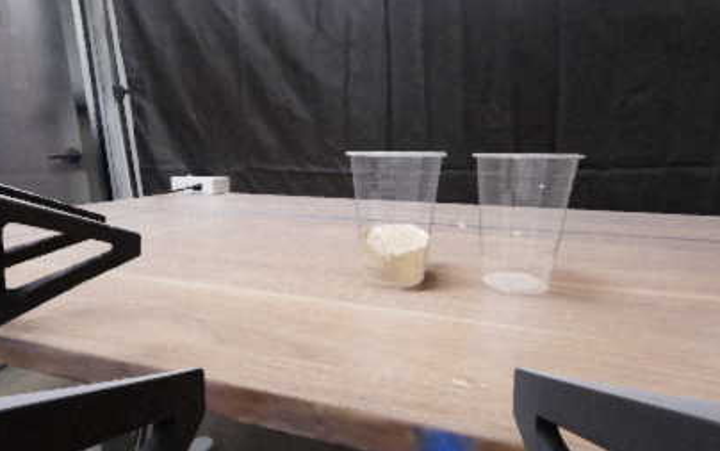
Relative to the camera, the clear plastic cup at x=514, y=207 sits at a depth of 11 inches.
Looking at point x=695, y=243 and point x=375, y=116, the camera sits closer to point x=695, y=243.
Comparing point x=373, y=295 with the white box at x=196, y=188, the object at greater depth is the white box at x=196, y=188.
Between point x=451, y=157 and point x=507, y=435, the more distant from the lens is point x=451, y=157.
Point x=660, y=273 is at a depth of 14 inches.
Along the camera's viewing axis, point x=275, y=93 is 37 inches out.
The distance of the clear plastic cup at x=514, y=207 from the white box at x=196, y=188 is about 36 inches.
